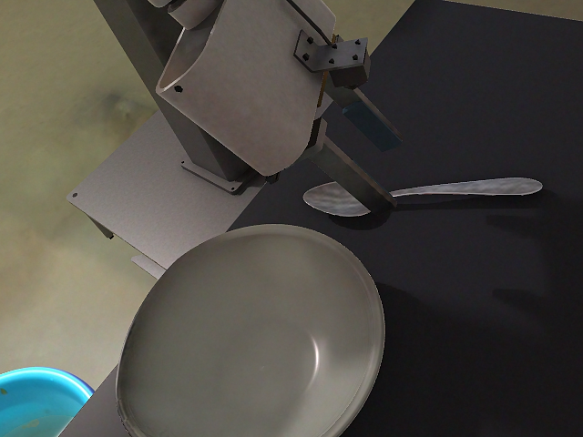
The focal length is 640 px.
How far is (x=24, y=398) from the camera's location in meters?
1.040

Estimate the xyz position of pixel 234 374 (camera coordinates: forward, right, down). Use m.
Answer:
(0.513, -0.046, 0.126)

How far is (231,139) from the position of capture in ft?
1.263

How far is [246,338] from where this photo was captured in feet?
1.741

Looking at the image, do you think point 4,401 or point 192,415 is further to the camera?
point 4,401

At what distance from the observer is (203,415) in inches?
19.26

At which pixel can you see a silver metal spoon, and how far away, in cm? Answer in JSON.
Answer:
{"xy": [525, 186], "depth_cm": 53.4}

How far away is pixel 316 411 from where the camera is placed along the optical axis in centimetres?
46.1

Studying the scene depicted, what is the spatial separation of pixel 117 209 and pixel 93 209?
6.3 centimetres

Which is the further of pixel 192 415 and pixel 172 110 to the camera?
pixel 172 110

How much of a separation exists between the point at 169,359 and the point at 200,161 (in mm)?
827

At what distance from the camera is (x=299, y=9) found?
422mm

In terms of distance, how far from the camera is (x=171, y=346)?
52.0 centimetres

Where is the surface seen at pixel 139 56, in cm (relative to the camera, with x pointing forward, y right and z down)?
(109.5, -26.0, -27.8)

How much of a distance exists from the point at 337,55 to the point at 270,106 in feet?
0.242

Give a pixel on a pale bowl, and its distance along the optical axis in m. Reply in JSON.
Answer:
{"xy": [311, 331], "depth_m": 0.514}

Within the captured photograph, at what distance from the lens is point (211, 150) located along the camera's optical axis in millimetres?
1212

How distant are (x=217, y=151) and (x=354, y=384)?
0.831 m

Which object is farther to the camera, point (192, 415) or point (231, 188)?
point (231, 188)
